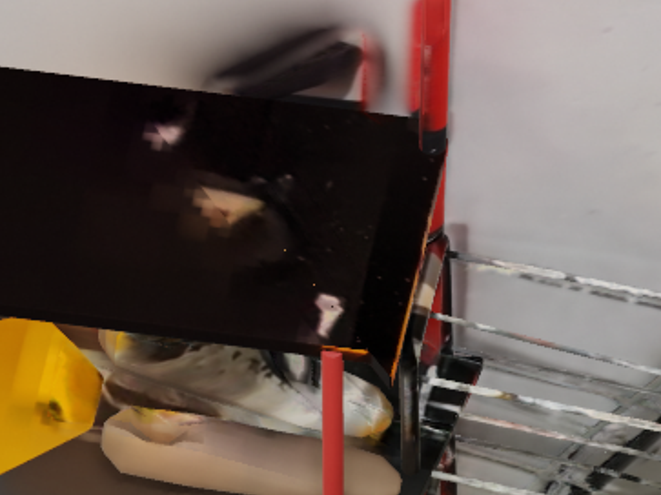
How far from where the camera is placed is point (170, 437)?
435.5cm

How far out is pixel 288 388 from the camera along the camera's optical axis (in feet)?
14.51

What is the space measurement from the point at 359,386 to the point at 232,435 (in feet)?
0.61

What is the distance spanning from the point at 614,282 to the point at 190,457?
1.570 feet

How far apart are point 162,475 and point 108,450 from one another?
0.206 ft

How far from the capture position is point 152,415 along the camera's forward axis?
434.3cm

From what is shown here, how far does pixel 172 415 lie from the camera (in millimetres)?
4340

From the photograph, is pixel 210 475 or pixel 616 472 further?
pixel 616 472

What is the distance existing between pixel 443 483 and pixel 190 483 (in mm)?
449

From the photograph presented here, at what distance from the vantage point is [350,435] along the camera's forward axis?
443.9 centimetres

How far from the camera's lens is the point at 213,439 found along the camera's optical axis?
14.156ft

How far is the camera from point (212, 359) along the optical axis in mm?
4426

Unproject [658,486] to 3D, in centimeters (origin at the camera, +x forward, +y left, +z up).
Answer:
(461.2, -36.2, -26.5)

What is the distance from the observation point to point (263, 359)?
4434mm

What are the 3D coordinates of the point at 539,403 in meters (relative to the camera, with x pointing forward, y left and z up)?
(4.259, -0.214, -0.159)

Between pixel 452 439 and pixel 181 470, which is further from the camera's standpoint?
pixel 452 439
